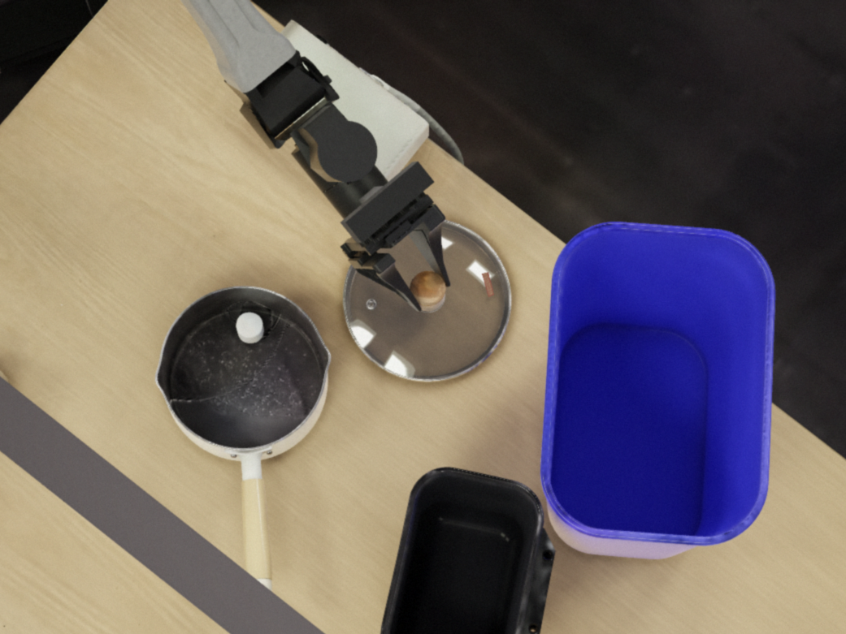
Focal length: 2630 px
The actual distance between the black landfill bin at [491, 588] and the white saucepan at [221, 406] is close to 0.33 meters.
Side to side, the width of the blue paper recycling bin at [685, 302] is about 0.20 meters.
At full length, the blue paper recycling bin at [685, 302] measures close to 0.33 meters.
